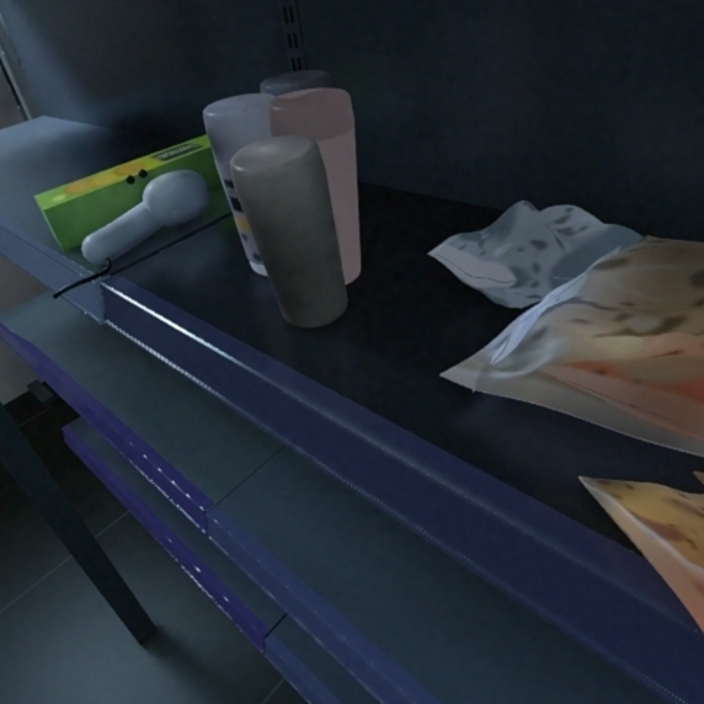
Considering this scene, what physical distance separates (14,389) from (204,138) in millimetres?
1520

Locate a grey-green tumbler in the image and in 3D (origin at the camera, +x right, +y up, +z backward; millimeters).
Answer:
(308, 240), at (-30, 76, -362)

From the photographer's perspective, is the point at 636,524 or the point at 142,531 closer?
the point at 636,524

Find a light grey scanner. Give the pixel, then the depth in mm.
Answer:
(180, 186), 569 mm

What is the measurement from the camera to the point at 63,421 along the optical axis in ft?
5.523

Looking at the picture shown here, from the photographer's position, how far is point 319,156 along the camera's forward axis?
0.346 m

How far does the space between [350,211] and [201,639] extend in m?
1.031

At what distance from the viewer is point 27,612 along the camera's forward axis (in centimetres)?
119.8

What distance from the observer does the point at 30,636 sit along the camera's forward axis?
3.786 feet

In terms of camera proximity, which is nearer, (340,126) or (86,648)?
(340,126)

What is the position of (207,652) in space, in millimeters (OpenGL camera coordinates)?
(-291, -599, -1092)

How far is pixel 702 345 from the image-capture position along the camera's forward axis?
0.248 metres

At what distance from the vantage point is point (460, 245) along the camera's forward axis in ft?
1.274

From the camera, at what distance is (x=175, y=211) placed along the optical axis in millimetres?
574

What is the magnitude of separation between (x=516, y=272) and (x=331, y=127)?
16.2 cm

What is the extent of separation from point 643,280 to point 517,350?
0.274ft

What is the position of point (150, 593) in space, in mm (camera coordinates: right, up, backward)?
(-449, -534, -1202)

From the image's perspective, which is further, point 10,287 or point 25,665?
point 10,287

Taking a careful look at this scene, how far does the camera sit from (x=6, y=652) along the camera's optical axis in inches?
44.59
